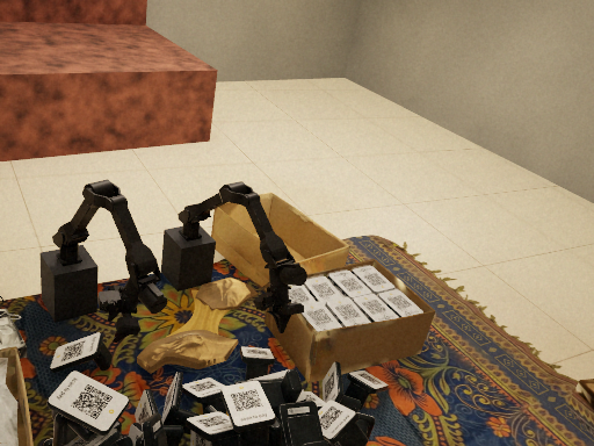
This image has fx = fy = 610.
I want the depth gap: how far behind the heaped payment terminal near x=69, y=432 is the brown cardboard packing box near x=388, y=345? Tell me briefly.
Roughly 2.3 feet.
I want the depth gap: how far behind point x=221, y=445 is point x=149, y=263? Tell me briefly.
Roughly 0.8 feet.
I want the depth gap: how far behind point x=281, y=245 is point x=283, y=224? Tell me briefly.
Roughly 2.6 feet.
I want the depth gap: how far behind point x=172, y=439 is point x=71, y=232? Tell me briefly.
Roughly 0.9 feet.
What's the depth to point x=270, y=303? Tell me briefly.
Looks like 6.0 feet.
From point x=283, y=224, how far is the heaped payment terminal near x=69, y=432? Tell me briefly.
Around 4.8 feet, point to point.
